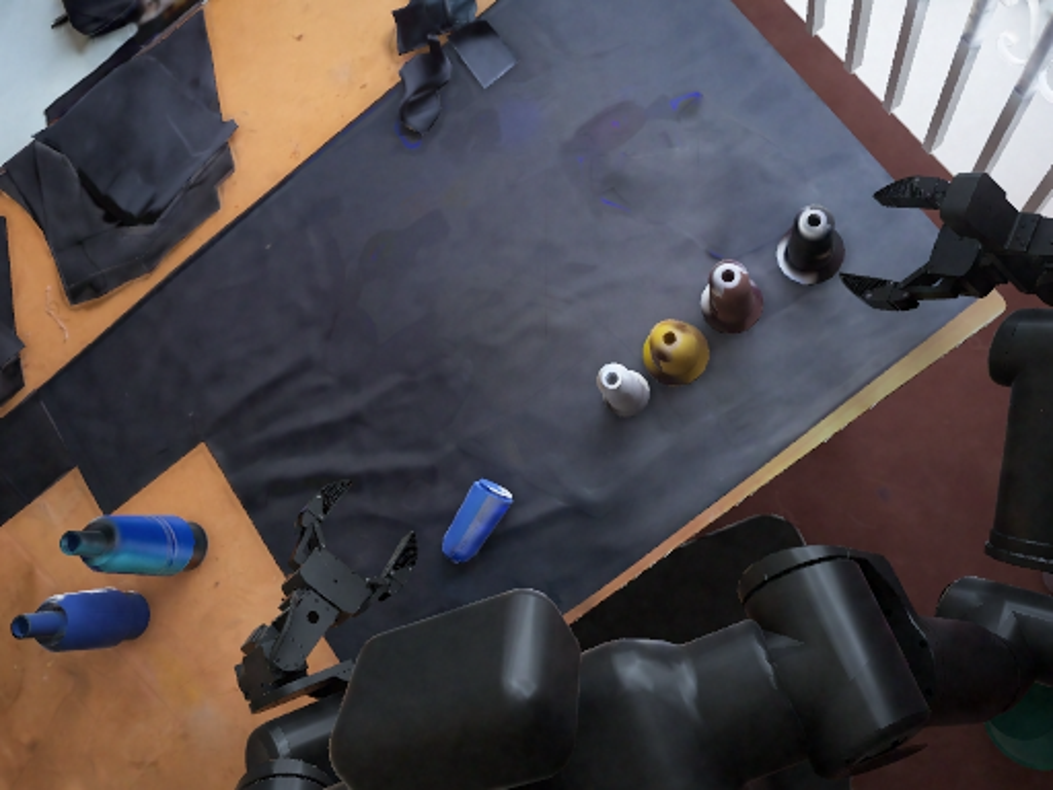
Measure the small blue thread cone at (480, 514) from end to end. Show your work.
True span ≈ 11.2 cm
Opposite edges: (454, 562), (497, 484)
Apparent span = √((497 - 454)² + (562 - 484)²) = 89 px
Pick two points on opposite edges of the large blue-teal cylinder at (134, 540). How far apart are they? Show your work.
True span ≈ 7.4 cm
Opposite edges: (134, 514), (134, 573)
Apparent span = 573 - 514 = 59 px
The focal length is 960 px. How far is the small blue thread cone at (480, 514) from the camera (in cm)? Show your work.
Distance from the camera = focal length · true span / apparent span = 960 · 11.2 / 89 = 120.8 cm
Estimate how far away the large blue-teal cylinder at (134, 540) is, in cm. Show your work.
Distance from the camera = focal length · true span / apparent span = 960 · 7.4 / 59 = 120.4 cm
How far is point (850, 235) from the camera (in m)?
1.194
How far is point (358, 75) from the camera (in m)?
1.405
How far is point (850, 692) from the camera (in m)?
0.612
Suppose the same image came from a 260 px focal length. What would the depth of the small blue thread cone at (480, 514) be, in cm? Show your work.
Distance from the camera = focal length · true span / apparent span = 260 · 11.2 / 89 = 32.7 cm
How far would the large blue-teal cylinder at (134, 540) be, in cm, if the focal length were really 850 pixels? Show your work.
Distance from the camera = focal length · true span / apparent span = 850 · 7.4 / 59 = 106.6 cm
